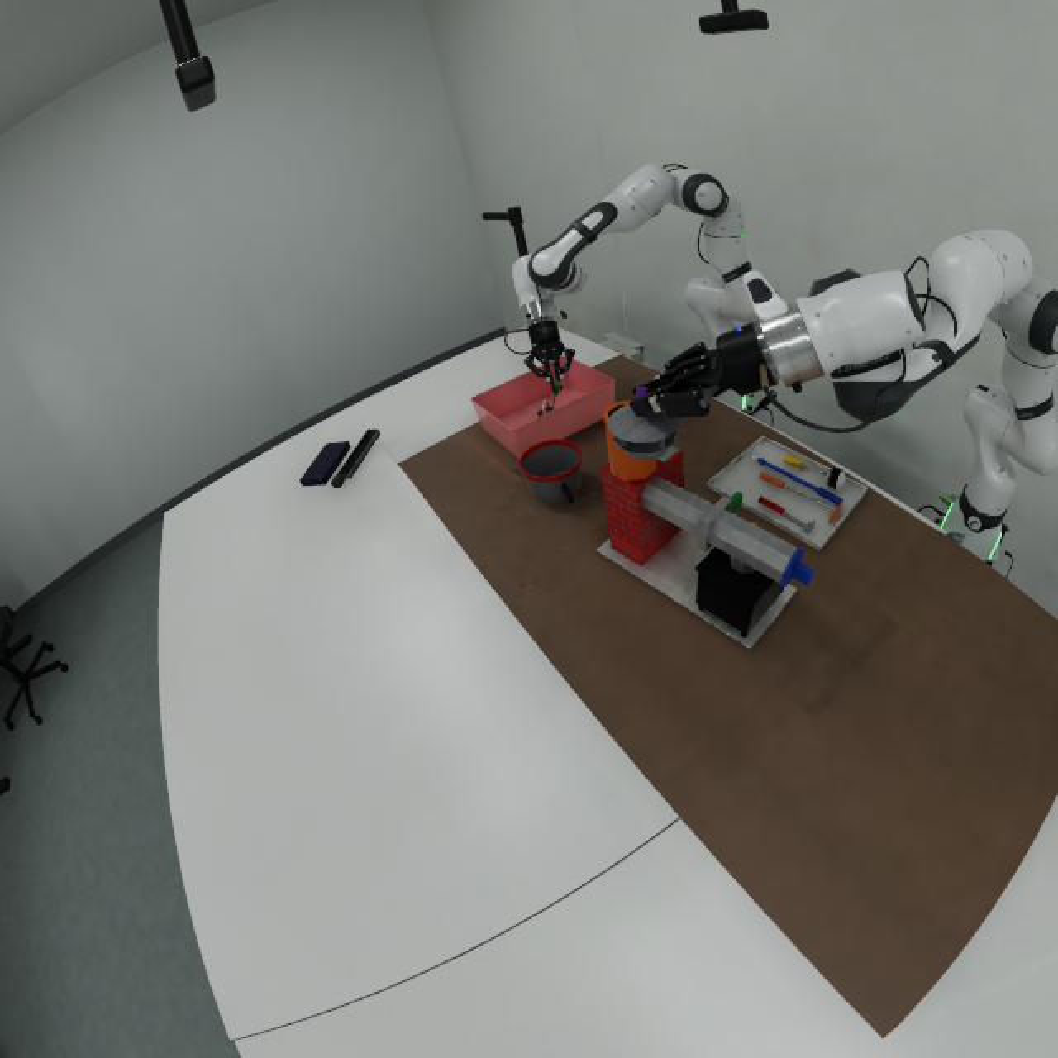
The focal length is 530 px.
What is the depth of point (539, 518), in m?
1.15
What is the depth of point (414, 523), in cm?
121.9
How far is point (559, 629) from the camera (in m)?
0.93
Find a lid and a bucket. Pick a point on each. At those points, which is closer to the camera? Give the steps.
Lid: pixel (637, 440), depth ≈ 61.2 cm
Bucket: pixel (551, 471), depth ≈ 124.4 cm
Comparison: 61.2 < 124.4
Closer to the camera: lid
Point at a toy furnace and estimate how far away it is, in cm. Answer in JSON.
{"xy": [714, 579], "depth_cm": 78.8}
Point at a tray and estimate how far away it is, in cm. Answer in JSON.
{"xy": [749, 480], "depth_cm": 109.3}
